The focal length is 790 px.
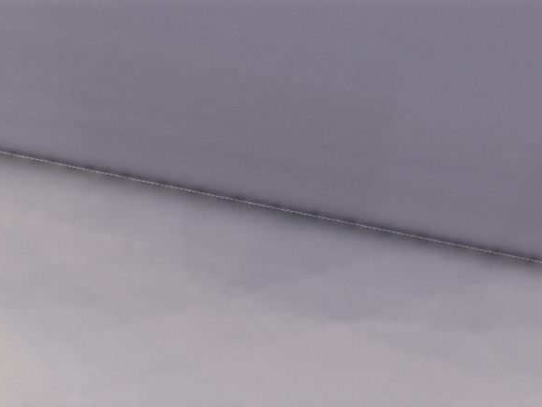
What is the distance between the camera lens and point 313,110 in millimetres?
181

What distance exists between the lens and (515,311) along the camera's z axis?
0.658 feet

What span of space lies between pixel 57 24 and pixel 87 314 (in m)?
0.072

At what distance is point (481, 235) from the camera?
0.671 ft

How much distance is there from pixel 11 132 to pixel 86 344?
6.4cm

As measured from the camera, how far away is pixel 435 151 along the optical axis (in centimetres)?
18.2

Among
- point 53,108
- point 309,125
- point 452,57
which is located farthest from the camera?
point 53,108

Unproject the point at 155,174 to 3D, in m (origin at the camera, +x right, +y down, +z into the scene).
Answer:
(-0.032, -0.008, 0.220)

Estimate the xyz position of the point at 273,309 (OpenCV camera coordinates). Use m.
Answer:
(0.001, 0.027, 0.202)

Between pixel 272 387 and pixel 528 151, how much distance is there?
0.082 meters

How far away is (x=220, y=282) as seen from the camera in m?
0.207

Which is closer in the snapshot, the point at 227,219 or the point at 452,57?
the point at 452,57

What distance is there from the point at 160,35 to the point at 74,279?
71mm

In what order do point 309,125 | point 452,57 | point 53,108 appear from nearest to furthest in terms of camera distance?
1. point 452,57
2. point 309,125
3. point 53,108

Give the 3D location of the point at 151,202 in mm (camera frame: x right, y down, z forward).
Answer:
(-33, 0, 221)

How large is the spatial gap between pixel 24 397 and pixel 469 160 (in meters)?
0.118

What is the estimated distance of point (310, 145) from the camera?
0.192 metres

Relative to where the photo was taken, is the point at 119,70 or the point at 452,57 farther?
the point at 119,70

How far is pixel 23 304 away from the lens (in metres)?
0.204

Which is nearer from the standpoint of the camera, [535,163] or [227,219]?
[535,163]

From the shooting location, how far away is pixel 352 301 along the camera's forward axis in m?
0.203

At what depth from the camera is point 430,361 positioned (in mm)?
194

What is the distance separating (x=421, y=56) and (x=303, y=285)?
7.3cm
